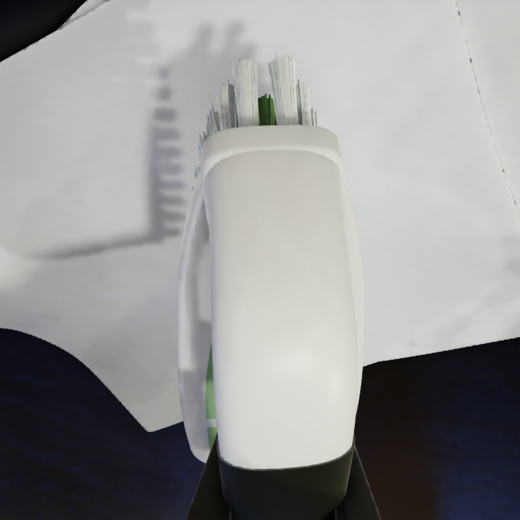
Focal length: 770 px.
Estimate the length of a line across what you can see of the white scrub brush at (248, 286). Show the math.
Physical size ~ 3.3 cm
Opposite edges: (178, 286), (364, 286)
Size in pixels = 364 - 178 = 186 px
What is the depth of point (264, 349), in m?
0.097
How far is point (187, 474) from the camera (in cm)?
38.0
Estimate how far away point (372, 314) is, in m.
0.261
